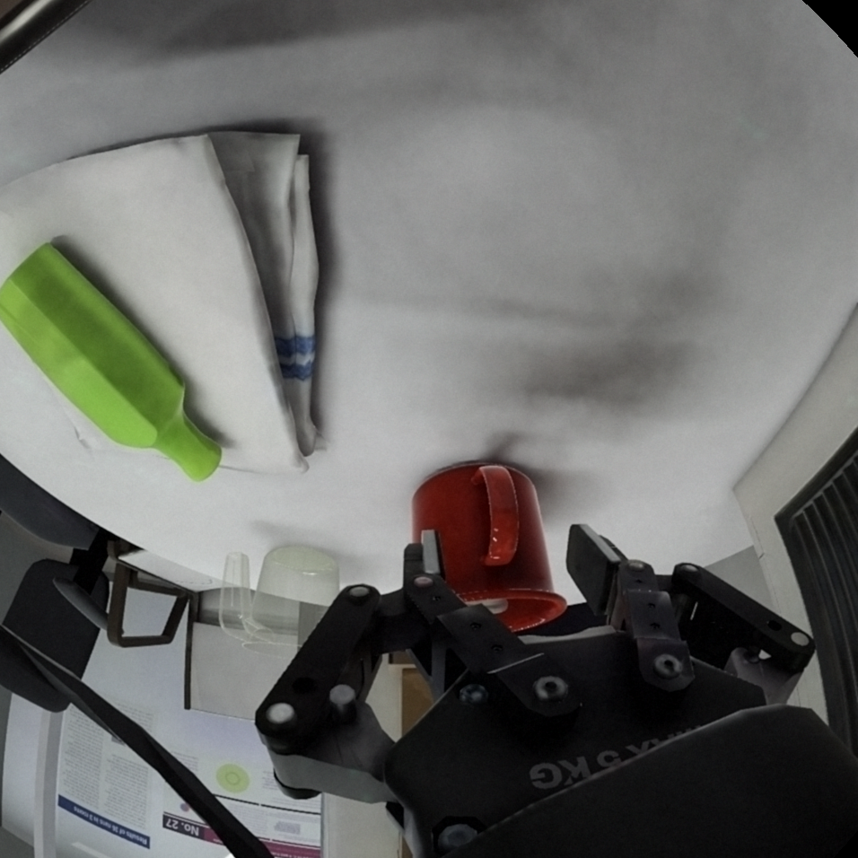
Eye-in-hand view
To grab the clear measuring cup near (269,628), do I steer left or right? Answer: left
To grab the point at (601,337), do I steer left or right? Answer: right
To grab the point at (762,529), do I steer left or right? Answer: right
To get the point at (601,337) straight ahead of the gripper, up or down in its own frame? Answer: up
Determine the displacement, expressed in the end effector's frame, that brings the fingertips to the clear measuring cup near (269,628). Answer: 13.7 cm to the left; 11.2 cm down; 8.6 cm forward
